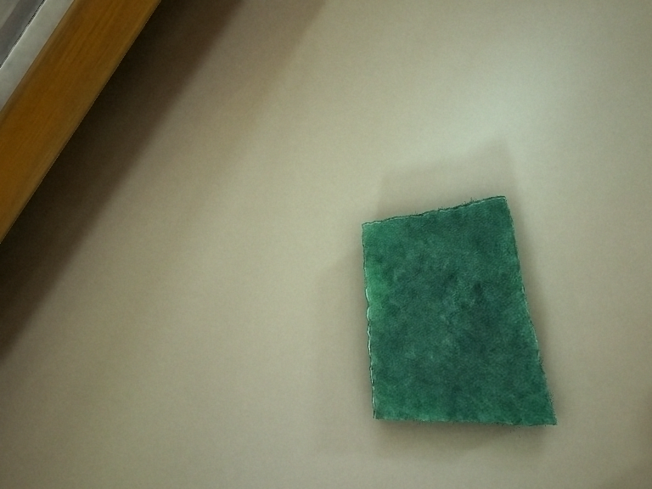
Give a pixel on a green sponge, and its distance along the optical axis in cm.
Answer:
(456, 289), 12.3 cm

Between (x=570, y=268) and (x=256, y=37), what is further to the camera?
(x=256, y=37)

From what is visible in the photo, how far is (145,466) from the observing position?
0.599 feet

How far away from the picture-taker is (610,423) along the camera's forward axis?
0.365 ft

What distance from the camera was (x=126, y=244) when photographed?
24.4cm

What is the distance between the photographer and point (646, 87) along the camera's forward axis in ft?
0.442

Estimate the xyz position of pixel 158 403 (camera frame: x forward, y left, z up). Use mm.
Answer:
(191, 99, -94)

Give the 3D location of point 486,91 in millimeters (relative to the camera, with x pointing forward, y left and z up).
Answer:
(163, -81, 77)

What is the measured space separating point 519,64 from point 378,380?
164 millimetres

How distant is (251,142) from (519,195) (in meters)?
0.164

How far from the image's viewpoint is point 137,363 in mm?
206

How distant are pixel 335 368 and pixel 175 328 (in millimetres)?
110

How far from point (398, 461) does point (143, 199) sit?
0.242 m

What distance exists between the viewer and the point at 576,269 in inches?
5.01

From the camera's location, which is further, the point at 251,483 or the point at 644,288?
the point at 251,483

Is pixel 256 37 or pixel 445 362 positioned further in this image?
pixel 256 37

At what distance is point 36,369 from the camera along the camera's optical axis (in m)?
0.246

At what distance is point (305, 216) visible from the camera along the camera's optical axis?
0.186 meters
